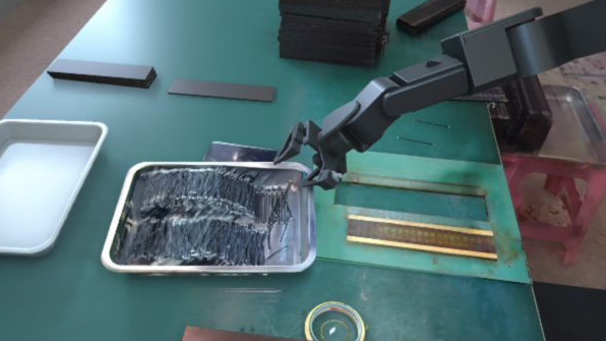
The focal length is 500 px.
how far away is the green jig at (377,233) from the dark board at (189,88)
Looks like 63.5 centimetres.
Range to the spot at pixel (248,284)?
It's about 86.6 centimetres away.
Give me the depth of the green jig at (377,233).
It's 94.1 centimetres away.
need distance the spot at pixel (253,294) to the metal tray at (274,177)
26.2 centimetres
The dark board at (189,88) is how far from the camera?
Around 127.1 centimetres.
